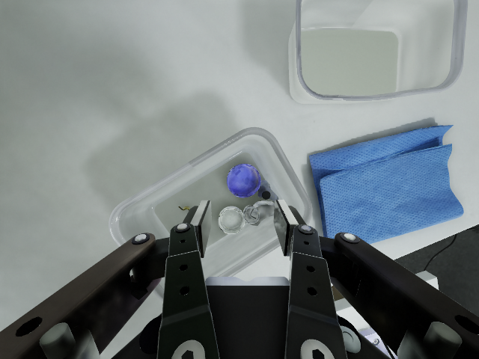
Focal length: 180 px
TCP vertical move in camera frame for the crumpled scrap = down
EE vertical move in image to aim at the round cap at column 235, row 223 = down
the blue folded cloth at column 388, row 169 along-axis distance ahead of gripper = 0.101 m
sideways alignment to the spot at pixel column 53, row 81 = left by 0.199 m
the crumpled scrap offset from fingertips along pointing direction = 0.067 m
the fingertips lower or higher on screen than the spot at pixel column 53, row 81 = lower
